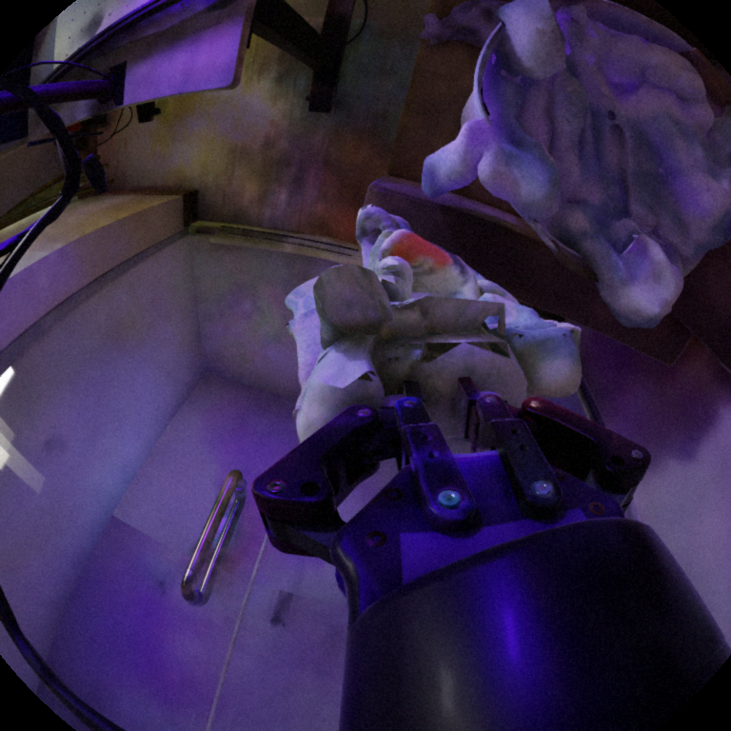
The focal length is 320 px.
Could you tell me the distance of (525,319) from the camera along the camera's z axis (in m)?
0.192

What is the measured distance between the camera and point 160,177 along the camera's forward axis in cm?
101.8

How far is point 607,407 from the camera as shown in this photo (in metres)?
0.727

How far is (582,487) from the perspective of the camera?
0.245 ft

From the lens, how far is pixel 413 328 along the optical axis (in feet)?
0.523

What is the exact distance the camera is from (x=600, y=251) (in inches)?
11.27

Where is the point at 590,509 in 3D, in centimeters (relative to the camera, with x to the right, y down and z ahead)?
(6.1, 3.9, 6.6)

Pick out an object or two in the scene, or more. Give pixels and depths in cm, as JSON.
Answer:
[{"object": "crumpled towel", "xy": [593, 143], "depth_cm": 26.8}]

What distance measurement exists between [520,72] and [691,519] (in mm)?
780

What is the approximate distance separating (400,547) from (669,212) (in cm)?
49.8

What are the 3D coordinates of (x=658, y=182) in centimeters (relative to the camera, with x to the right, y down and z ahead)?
(38.1, -23.8, 24.3)

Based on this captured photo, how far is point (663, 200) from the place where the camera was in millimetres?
249

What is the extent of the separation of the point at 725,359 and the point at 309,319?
2.090ft

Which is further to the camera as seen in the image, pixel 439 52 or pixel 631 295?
pixel 439 52

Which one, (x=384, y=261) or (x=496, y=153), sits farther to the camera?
(x=496, y=153)

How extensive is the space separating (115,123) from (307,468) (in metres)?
1.766

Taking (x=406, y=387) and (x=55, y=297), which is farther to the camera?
(x=55, y=297)

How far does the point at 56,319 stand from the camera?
0.584 m
